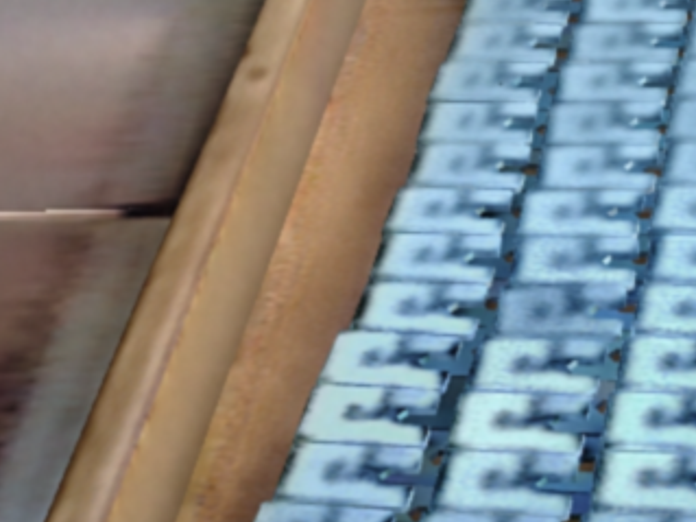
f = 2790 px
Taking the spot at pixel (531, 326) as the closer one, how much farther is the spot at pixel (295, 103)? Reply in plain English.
Around 12.1 centimeters, I think.
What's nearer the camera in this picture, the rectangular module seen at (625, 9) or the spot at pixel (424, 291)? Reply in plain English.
The spot at pixel (424, 291), I think.
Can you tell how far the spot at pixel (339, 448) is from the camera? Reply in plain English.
I'd say 65.0 centimeters.
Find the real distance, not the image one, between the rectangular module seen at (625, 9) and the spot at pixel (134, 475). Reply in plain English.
Somewhere around 25.2 centimeters.
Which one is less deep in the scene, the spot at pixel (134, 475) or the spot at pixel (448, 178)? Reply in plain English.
That would be the spot at pixel (134, 475).
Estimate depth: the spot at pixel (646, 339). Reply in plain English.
The camera is 67.6 centimeters from the spot at pixel (646, 339).
